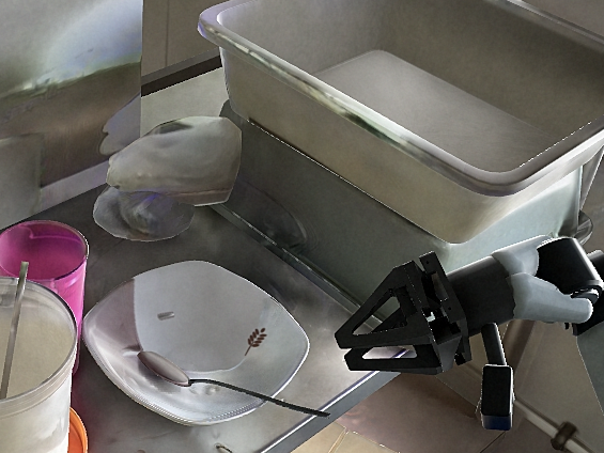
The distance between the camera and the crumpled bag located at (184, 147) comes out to 107.2cm.
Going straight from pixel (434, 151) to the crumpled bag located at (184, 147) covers 28.8cm.
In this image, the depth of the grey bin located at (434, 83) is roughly 125.0cm.
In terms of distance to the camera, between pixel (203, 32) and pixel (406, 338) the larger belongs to pixel (203, 32).
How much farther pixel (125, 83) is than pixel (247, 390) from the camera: 22.4cm.
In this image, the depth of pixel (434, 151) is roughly 92.8cm.
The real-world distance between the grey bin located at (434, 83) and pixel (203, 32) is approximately 32.4cm.
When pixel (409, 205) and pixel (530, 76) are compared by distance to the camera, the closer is pixel (409, 205).
